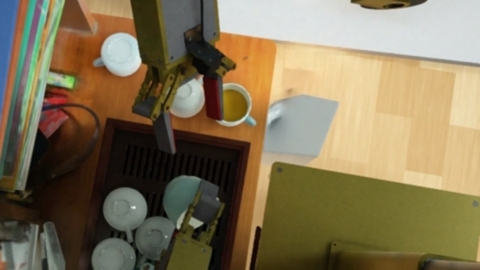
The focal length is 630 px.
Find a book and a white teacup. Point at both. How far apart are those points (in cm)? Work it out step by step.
Book: pixel (10, 147), depth ≈ 73.5 cm
White teacup: pixel (109, 256), depth ≈ 89.8 cm
Difference across the image ≈ 17.5 cm
Depth difference = 89.8 - 73.5 = 16.3 cm
Distance = √(difference across the image² + depth difference²) = √(17.5² + 16.3²) = 23.9 cm
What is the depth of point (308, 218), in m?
1.463
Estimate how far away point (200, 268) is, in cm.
62.4
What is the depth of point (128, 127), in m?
0.950
